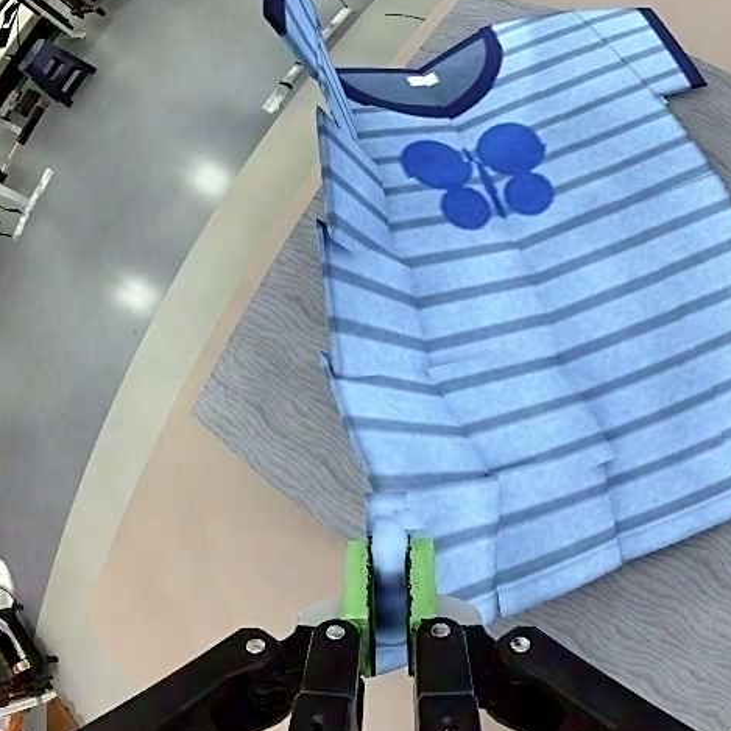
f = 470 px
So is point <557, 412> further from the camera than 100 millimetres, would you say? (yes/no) yes
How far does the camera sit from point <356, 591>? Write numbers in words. one hundred nineteen millimetres
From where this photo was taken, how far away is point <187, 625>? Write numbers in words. four hundred forty-one millimetres
